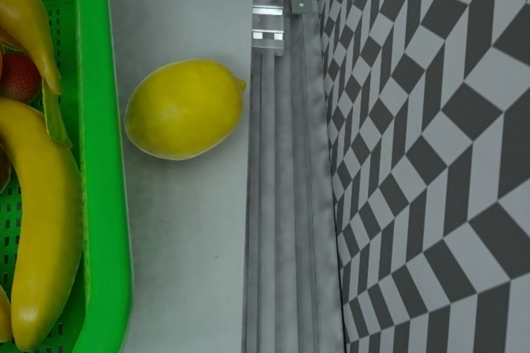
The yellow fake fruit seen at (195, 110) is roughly 7 cm across.
